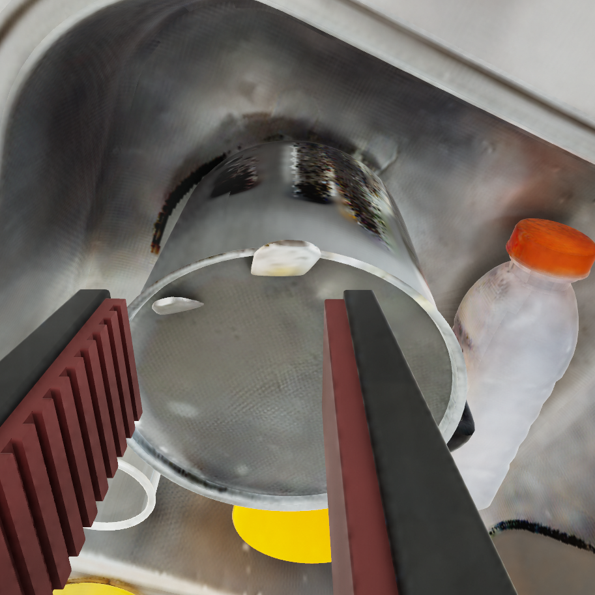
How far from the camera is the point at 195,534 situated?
355 mm

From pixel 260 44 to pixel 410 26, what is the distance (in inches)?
5.21

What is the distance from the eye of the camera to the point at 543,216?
0.30 metres

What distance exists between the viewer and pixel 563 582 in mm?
345

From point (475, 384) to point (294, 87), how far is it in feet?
0.66

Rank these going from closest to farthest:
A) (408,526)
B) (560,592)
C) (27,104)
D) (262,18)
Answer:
(408,526)
(27,104)
(262,18)
(560,592)

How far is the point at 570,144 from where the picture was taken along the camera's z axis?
15.7 centimetres

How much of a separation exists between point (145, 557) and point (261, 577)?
3.14 inches

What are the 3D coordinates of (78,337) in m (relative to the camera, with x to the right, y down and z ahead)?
(-0.028, 0.005, 0.066)

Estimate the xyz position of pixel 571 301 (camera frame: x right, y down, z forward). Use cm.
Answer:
(15.3, 0.2, 28.1)

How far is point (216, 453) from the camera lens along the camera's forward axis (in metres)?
0.23

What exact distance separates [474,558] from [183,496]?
1.210ft

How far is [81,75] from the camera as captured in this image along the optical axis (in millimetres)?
194

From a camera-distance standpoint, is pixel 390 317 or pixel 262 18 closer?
pixel 390 317

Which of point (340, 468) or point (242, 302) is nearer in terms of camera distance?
point (340, 468)

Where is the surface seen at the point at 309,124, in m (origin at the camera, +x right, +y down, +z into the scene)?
(0.007, -0.095, 0.274)

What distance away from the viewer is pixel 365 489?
4.3 cm

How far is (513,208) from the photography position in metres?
0.30

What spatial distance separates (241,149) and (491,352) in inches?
7.22

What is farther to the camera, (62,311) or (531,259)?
(531,259)

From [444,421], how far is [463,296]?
141 millimetres

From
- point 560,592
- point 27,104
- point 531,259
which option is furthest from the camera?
point 560,592

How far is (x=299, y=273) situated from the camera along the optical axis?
0.17 m
